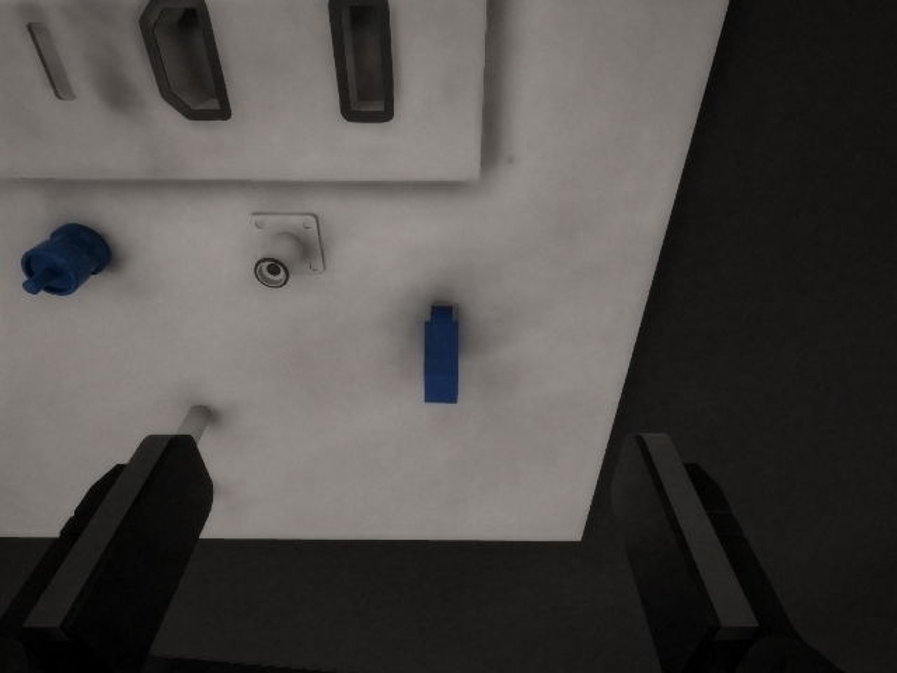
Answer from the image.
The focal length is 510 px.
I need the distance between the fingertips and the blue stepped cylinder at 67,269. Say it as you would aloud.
Ten centimetres.

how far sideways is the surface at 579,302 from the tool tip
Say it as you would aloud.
Right: five centimetres.

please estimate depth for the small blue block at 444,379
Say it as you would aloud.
Thirteen centimetres.

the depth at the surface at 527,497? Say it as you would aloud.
Twenty centimetres.

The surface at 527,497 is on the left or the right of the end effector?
Right.

